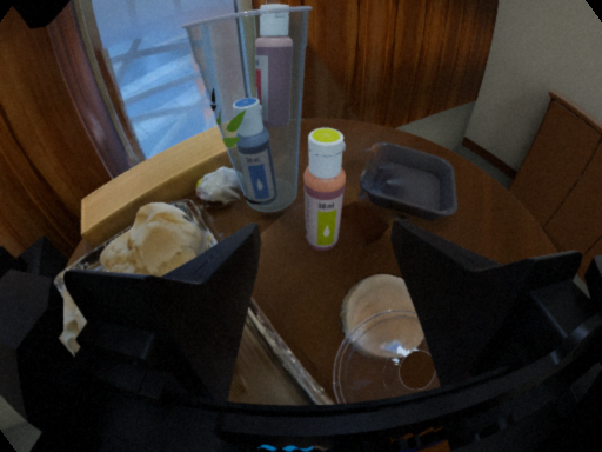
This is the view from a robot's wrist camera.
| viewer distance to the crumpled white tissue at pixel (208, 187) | 23.9 centimetres |
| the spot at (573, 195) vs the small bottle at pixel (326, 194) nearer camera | the small bottle at pixel (326, 194) |
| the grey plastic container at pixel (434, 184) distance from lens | 26.8 centimetres |
